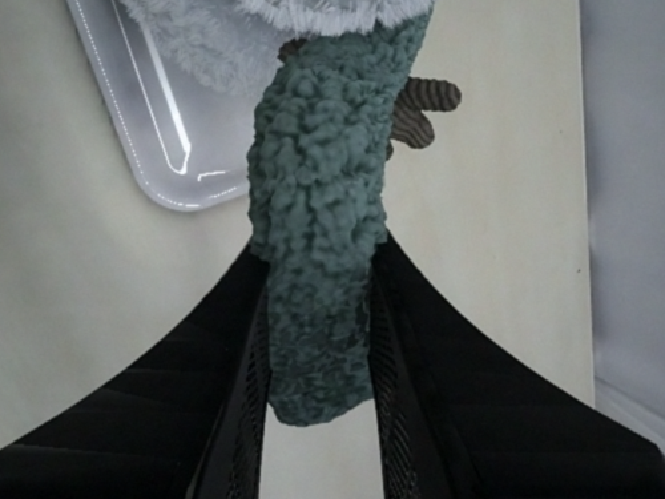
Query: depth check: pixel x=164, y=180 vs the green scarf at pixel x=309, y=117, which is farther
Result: Pixel x=164, y=180, by depth.
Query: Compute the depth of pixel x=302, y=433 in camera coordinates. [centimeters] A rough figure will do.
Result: Roughly 36 cm from the viewpoint.
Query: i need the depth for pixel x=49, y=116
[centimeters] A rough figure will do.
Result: Roughly 20 cm from the viewpoint.
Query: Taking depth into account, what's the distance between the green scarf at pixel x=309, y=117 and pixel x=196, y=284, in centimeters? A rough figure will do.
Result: It's about 21 cm.
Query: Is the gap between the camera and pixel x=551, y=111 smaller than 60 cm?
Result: yes
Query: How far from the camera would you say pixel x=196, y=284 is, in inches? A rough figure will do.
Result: Depth: 11 in.
